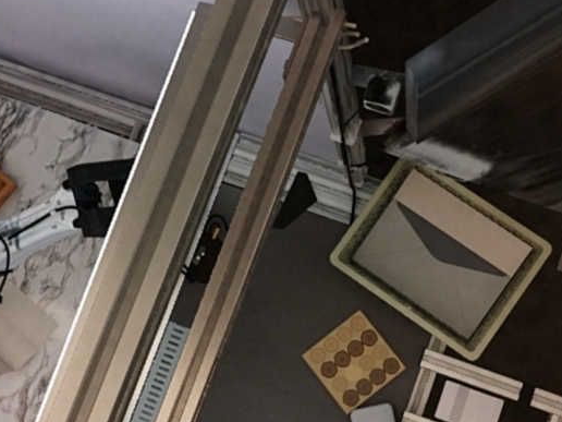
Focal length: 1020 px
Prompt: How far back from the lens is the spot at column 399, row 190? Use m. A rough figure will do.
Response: 1.6 m

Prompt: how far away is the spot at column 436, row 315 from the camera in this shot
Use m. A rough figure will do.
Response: 1.6 m

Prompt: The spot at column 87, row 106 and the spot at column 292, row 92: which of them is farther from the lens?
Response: the spot at column 87, row 106

